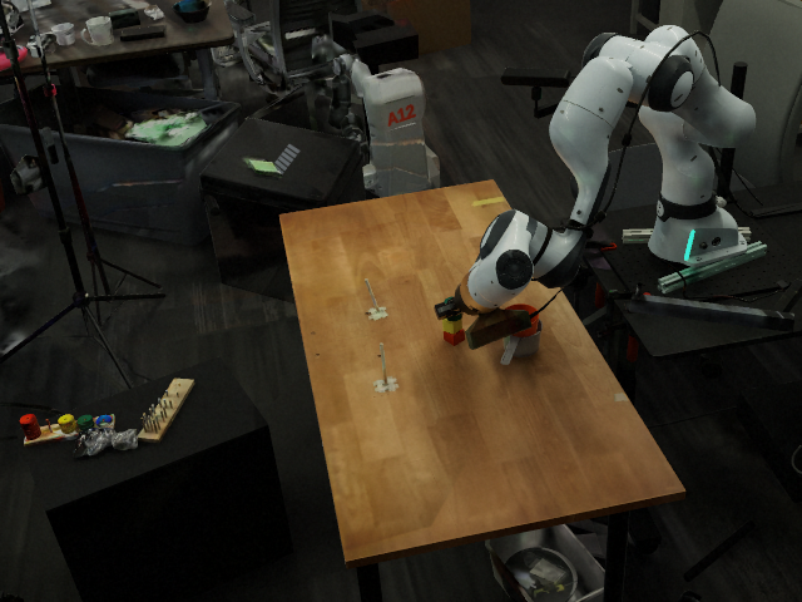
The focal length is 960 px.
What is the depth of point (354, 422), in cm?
188.1
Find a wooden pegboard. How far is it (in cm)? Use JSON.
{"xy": [171, 398], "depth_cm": 234.0}
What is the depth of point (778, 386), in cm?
278.7
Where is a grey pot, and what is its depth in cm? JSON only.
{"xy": [513, 345], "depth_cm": 194.8}
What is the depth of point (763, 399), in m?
2.749
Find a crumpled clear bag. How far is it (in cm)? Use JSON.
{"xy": [98, 442], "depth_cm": 220.8}
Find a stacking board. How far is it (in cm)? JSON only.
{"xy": [54, 433], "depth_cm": 226.5}
